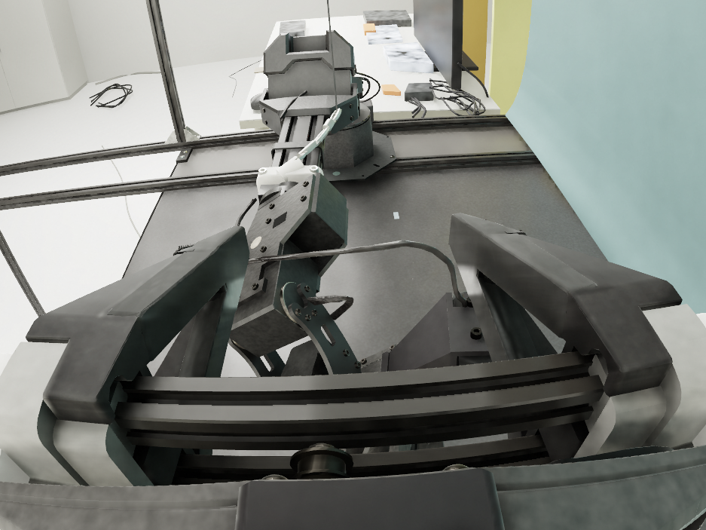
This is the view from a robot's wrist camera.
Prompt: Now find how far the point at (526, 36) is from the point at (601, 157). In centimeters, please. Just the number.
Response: 99.2

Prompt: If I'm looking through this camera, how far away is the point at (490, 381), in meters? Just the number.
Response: 0.084

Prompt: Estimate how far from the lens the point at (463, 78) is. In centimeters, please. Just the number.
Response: 125.3

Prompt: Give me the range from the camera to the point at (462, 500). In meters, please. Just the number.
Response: 0.046

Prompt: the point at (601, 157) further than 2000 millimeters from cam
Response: no

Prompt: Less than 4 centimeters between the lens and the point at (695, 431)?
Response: no

